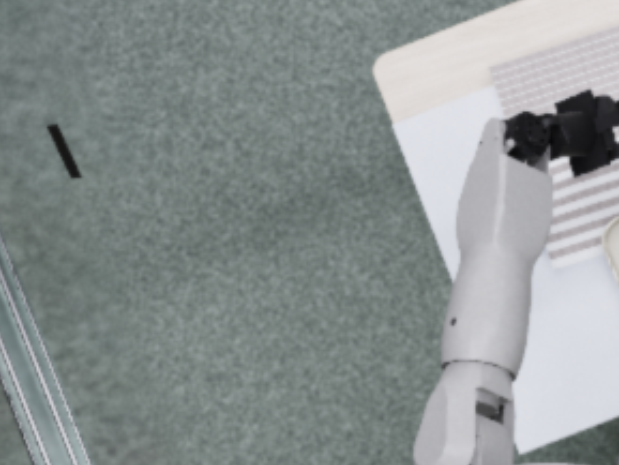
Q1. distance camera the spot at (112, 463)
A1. 17.0 feet

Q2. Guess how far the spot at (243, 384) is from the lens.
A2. 17.0 feet

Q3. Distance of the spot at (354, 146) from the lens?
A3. 17.1 feet

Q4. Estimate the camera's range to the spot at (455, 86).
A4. 14.9 feet

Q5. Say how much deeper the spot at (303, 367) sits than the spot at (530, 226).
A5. 3.6 feet

